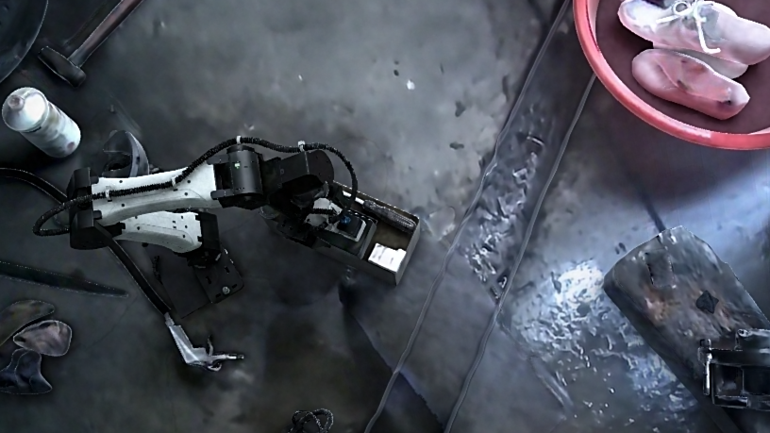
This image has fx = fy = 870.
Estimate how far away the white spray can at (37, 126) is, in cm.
162.1
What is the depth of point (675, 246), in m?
1.483
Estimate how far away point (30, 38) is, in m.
1.796
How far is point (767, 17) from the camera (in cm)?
163.4
